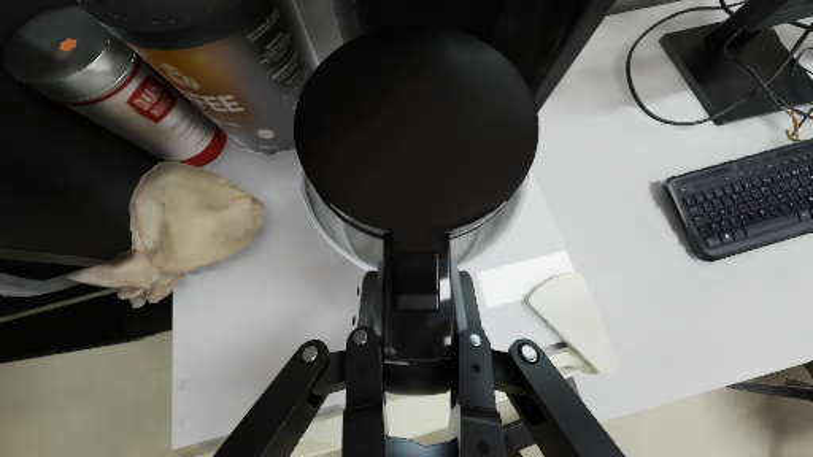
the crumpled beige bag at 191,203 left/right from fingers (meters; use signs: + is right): -0.24
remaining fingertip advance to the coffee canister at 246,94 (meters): 0.20
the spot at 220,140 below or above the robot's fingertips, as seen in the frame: above
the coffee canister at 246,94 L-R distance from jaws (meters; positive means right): -0.17
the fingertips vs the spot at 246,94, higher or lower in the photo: lower
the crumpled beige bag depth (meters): 0.26
